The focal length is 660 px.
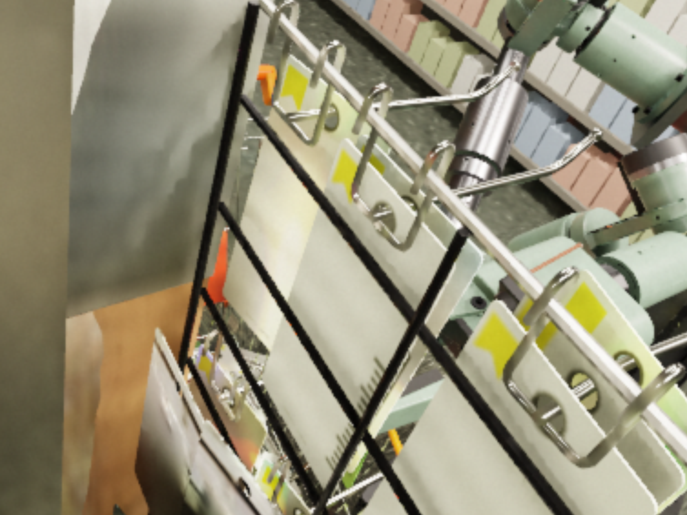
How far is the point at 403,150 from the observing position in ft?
0.516

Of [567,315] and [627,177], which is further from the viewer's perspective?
[627,177]

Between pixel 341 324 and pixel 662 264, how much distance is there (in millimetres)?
362

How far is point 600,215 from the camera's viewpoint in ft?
2.068

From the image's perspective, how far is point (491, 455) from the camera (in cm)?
16.7

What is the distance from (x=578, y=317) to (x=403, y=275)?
4.7 cm

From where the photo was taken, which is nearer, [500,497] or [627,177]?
[500,497]

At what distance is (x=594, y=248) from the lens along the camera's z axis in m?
0.616

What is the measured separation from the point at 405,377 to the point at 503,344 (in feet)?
0.189

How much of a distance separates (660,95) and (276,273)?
29.39 inches

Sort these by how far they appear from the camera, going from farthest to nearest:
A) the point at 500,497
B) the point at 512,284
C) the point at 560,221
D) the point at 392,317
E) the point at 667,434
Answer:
the point at 560,221 → the point at 512,284 → the point at 392,317 → the point at 500,497 → the point at 667,434

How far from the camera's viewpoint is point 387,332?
19.2cm

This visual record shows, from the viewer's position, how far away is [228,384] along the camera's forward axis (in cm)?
30.2

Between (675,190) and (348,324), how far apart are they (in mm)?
424

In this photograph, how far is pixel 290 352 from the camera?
243 millimetres

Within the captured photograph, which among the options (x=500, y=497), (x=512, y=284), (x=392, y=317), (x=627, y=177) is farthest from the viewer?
(x=627, y=177)

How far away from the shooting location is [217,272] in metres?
1.321

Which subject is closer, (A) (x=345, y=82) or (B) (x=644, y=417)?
(B) (x=644, y=417)

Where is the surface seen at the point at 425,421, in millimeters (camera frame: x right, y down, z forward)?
(23, 45, 189)

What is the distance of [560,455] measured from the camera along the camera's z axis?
14.7cm

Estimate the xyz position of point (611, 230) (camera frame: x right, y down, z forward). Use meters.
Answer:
(0.240, -0.026, 0.591)

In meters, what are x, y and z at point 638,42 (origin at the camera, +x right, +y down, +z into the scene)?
(0.375, -0.273, 0.812)

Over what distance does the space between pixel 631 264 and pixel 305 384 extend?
325mm
